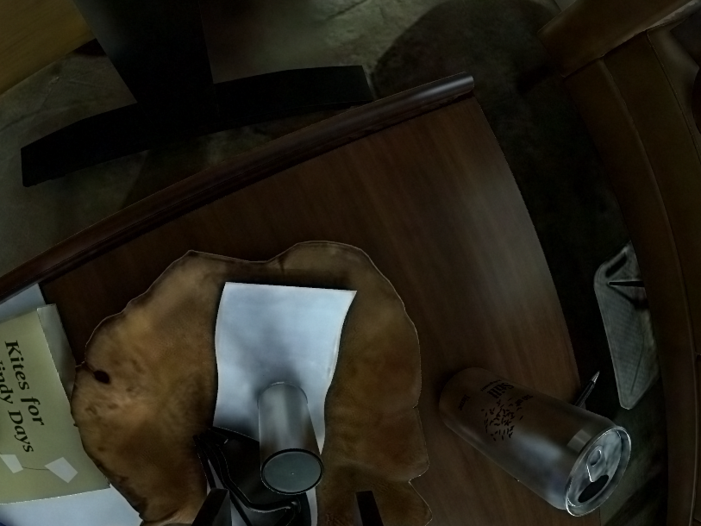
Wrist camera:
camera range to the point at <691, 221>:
48.8 cm
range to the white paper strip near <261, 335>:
23.1 cm
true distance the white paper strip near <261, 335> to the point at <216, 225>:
8.6 cm
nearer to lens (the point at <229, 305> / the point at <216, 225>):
the point at <229, 305>
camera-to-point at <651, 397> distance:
93.4 cm
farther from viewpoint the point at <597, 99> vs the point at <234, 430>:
the point at <597, 99>
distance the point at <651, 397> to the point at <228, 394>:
131.3 cm
